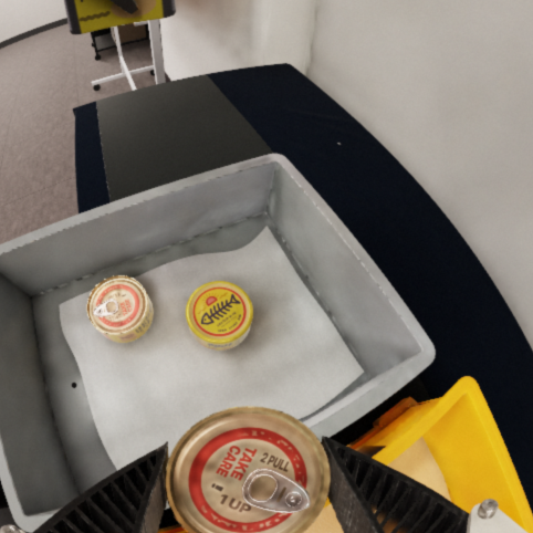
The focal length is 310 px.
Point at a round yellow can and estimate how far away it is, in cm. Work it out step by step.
Pixel: (221, 323)
Opposite edges: (219, 281), (219, 350)
Size in pixels = 350 − 281 = 69 px
True size ≈ 7.8 cm
Distance = focal length × true size / size in pixels = 310 × 7.8 / 69 = 35.0 cm
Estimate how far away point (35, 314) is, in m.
0.35
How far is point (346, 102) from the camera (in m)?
0.72
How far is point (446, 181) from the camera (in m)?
0.52
